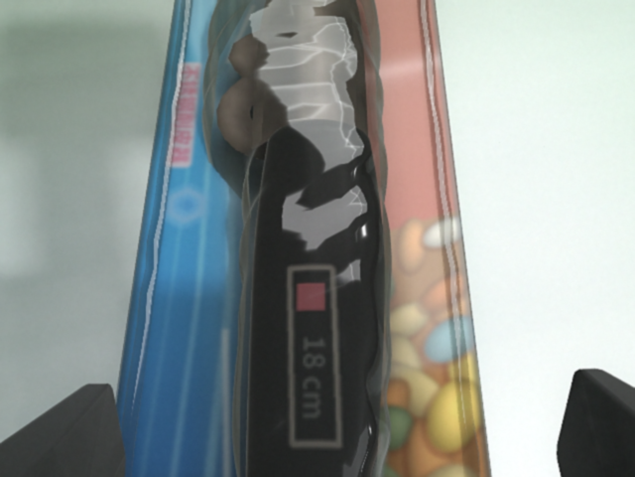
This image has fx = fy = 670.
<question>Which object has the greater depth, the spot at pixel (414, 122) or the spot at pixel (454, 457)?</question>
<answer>spot at pixel (414, 122)</answer>
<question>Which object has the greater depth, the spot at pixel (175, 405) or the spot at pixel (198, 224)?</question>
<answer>spot at pixel (198, 224)</answer>
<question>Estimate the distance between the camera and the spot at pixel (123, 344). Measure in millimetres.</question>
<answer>142</answer>
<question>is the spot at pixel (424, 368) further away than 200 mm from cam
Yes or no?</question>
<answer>No</answer>
